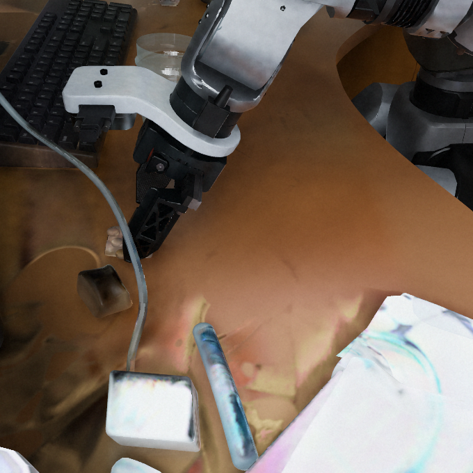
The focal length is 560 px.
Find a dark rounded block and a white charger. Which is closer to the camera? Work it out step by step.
Dark rounded block: at (105, 282), depth ≈ 38.4 cm
White charger: at (131, 402), depth ≈ 31.9 cm
Depths: 31.9 < 38.4
Closer to the camera: white charger
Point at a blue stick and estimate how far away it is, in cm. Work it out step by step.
Pixel: (207, 339)
Edges: (215, 398), (237, 391)
Span in the image = √((237 − 215)² + (398 − 391)²) = 23 px
True span ≈ 1.5 cm
Depth = focal length × true span ÷ span in the image = 560 × 1.5 ÷ 23 = 36.5 cm
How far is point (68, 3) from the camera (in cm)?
83.5
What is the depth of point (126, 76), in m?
0.376
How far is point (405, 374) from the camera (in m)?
0.338
